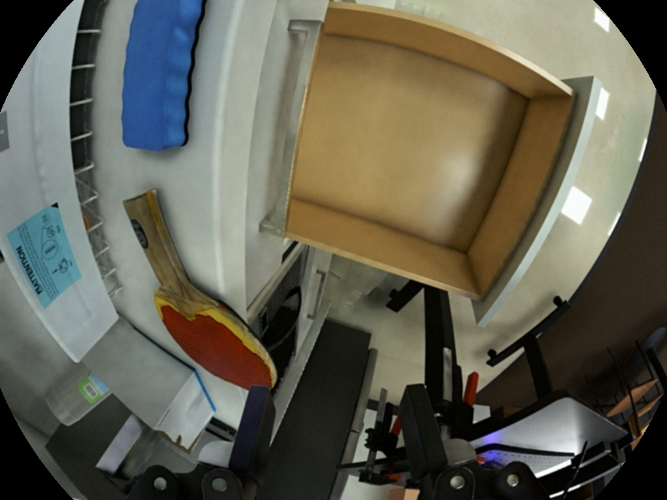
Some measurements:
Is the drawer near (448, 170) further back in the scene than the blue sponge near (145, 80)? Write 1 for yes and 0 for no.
1

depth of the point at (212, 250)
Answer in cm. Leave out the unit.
16.7

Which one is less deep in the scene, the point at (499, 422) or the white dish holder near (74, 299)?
white dish holder near (74, 299)

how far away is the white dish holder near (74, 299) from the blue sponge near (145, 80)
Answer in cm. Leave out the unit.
25.0

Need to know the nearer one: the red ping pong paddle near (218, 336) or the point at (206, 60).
point at (206, 60)

